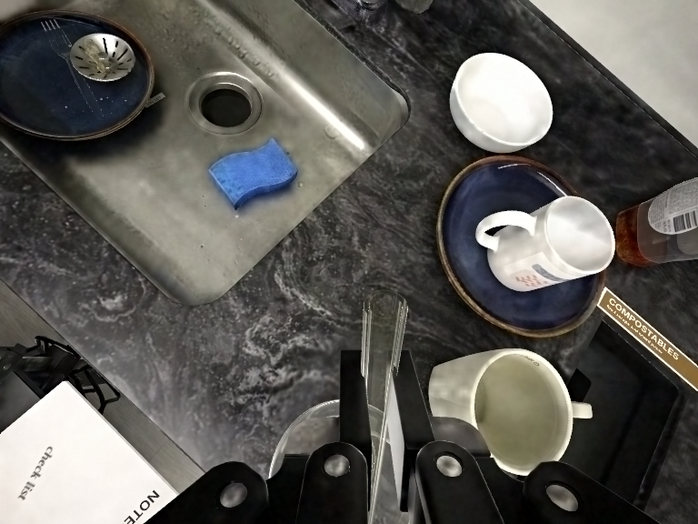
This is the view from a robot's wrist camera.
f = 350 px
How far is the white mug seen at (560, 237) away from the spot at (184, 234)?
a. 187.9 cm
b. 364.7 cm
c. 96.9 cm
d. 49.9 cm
d
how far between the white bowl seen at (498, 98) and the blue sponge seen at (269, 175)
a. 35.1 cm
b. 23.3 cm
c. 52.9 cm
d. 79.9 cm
a
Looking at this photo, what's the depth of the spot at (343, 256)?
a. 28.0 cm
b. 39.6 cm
b
